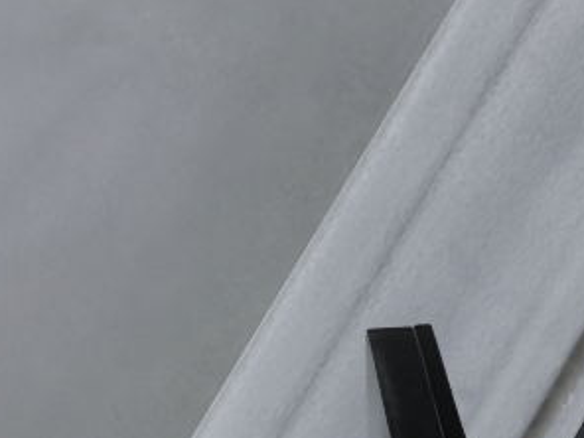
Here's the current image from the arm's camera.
Input: How far into the scene is the point at (336, 308), counting from the camera?
(1) 0.13 meters
(2) 0.28 meters
Output: 2
Input: How far into the scene is the point at (401, 52), counting from the camera?
(1) 0.20 meters
(2) 0.29 meters
(3) 0.63 meters
(4) 0.43 meters
Output: 2
Input: How far into the scene is the point at (127, 289), counting from the camera?
(1) 0.29 meters
(2) 0.45 meters
Output: 1
Input: How far into the scene is the point at (488, 289), counting from the camera?
(1) 0.28 meters
(2) 0.20 meters
(3) 0.13 meters
Output: 1
